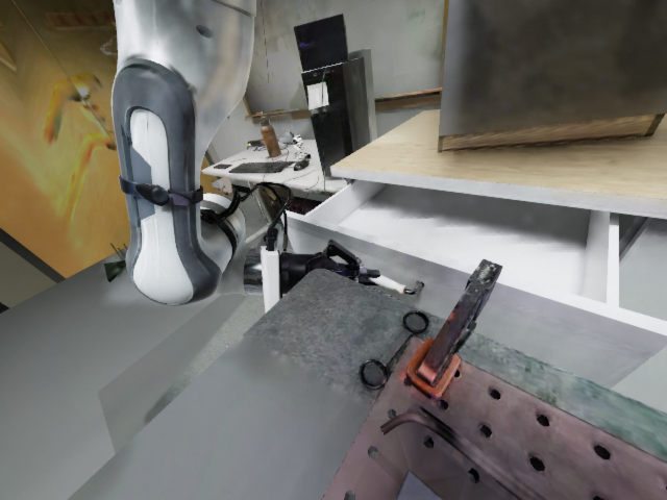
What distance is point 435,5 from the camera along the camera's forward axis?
1023 mm

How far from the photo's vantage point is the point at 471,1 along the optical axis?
0.410 metres

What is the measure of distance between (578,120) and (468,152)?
0.620 feet

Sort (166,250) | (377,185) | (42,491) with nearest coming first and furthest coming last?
(166,250) < (377,185) < (42,491)

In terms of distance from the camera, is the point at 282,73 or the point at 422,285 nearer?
the point at 422,285

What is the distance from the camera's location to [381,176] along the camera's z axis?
581 millimetres

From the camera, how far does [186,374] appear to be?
4.044ft

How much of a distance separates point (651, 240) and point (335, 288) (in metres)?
0.496

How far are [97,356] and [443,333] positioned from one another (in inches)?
82.75

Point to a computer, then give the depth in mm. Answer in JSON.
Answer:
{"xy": [337, 121], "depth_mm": 921}

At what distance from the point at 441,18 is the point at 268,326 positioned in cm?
146.9

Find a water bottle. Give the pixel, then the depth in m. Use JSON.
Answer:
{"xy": [272, 147], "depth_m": 1.612}

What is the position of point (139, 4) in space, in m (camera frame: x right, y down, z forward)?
(-0.145, -0.183, 0.173)

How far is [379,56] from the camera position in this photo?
1267 millimetres

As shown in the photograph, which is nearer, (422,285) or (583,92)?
(422,285)

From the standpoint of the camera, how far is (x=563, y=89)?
43.7 centimetres

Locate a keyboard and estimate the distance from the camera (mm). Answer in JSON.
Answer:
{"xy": [277, 168], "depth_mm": 1378}

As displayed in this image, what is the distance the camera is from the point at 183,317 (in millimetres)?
1569

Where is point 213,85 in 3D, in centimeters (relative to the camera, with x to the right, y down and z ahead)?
(-10.7, -14.6, 20.6)

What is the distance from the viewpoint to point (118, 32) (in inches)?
7.34
